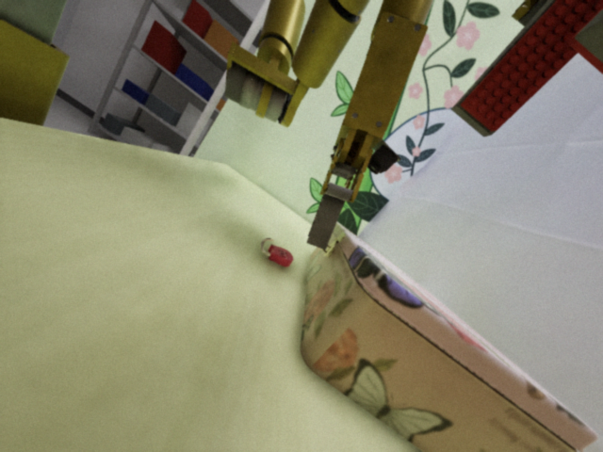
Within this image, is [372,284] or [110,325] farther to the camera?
[372,284]

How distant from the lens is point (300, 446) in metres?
0.082

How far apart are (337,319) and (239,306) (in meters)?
0.069

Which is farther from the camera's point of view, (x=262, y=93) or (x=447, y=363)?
(x=262, y=93)

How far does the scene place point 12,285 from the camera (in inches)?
2.65

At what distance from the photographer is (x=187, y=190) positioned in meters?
0.237

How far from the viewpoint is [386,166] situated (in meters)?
0.197

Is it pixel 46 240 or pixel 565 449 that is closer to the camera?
pixel 46 240

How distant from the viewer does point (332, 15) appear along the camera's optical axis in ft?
0.773

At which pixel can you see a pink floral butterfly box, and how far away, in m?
[409,342], 0.110 m

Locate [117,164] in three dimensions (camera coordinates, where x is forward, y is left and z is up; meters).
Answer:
(0.184, 0.190, 0.064)

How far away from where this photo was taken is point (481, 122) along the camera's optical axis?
0.290ft

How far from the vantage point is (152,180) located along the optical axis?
0.201 metres

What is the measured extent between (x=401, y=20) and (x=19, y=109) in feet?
1.174

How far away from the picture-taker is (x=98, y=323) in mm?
74

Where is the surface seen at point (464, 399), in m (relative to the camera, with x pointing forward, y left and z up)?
(0.113, -0.103, -0.110)

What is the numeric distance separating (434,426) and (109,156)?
1.184 feet

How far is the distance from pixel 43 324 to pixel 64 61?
269mm

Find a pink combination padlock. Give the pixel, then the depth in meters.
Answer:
(274, 255), 0.218 meters
